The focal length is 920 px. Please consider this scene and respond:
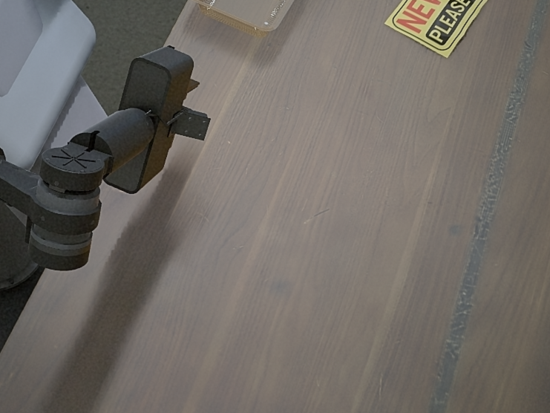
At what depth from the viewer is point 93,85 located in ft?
7.27

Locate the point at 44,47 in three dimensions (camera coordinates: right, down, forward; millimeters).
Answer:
(-352, -243, 1394)

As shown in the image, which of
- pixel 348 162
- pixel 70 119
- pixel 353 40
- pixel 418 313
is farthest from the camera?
pixel 70 119

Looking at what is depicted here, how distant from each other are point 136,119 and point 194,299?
0.25 meters

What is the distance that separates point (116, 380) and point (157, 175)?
263mm

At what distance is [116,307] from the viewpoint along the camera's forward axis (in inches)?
41.70

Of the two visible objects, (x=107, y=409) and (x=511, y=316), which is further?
(x=511, y=316)

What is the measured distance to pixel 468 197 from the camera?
116.2cm

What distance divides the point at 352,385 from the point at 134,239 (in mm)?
310

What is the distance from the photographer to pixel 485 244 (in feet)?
3.72

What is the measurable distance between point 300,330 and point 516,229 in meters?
0.31

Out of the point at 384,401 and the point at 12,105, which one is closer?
the point at 384,401

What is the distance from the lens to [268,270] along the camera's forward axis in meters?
1.09

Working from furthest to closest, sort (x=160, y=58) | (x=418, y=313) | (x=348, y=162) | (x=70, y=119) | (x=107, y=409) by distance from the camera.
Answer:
(x=70, y=119)
(x=348, y=162)
(x=418, y=313)
(x=107, y=409)
(x=160, y=58)

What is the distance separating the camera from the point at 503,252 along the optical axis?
1131mm

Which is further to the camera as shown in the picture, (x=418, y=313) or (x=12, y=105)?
(x=12, y=105)

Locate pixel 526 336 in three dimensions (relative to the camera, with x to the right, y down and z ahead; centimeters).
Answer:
(29.7, 15.4, 108.3)

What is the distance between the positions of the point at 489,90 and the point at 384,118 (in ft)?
0.51

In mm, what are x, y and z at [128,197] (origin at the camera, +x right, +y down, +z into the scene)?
(-180, -10, 1123)

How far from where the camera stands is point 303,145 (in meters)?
1.18

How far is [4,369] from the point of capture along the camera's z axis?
1016mm

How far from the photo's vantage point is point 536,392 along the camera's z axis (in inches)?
41.47

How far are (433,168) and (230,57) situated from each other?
30.8 cm
